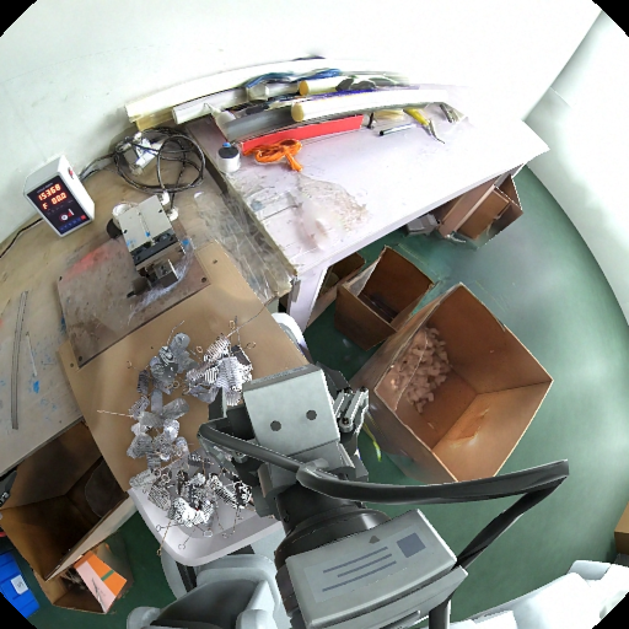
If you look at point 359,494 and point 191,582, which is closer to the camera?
point 359,494

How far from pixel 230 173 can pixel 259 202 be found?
0.378 feet

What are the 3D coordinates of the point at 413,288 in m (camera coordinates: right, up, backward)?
(0.392, 0.105, -1.098)

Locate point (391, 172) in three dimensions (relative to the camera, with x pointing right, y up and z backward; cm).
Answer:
(19.5, 35.9, -65.5)

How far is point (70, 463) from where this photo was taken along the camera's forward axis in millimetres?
713

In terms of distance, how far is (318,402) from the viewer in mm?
151

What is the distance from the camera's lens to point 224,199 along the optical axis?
57.5cm

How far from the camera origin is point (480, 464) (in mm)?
758

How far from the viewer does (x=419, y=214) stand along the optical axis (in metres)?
0.77

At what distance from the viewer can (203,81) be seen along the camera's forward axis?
0.52 metres

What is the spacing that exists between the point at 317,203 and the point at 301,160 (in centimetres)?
14.4

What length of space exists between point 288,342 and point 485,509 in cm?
139.5

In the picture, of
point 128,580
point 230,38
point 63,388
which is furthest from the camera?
point 128,580

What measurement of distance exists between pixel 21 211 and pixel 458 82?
1.86 meters

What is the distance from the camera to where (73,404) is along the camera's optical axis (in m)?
0.39

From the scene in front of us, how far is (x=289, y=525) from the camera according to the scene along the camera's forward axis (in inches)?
5.06

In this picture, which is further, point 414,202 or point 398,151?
point 398,151
